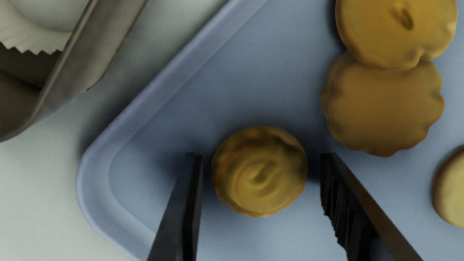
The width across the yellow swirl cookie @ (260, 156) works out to 40 millimeters.
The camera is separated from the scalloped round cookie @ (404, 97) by 132 millimeters.
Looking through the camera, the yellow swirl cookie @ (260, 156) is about 139 millimeters away.
